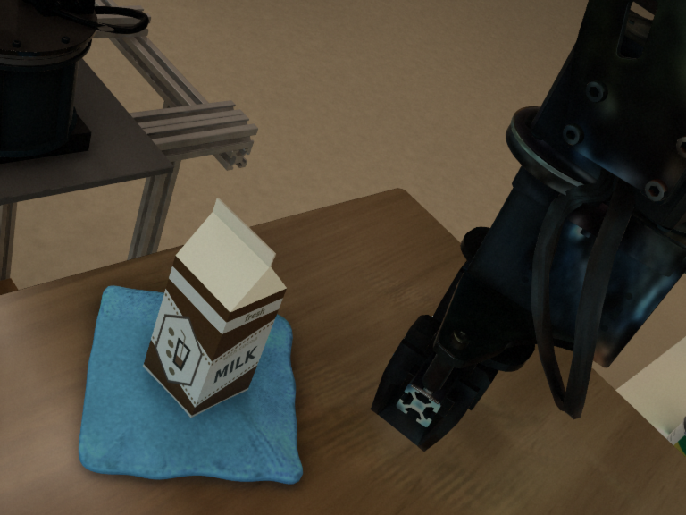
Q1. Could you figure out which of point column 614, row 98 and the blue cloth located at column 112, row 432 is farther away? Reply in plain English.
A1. The blue cloth located at column 112, row 432, by depth.

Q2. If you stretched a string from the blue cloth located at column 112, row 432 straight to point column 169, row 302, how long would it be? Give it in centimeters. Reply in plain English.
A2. Just about 6.7 cm.

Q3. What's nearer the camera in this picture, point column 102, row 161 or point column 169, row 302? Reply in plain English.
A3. Closer: point column 169, row 302

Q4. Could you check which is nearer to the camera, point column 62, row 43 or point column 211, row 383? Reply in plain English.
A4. Point column 211, row 383 is nearer.

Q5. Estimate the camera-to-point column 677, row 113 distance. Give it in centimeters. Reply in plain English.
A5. The camera is 16.2 cm from point column 677, row 113.

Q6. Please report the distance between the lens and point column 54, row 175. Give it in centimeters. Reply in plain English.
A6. It's about 47.3 cm away.

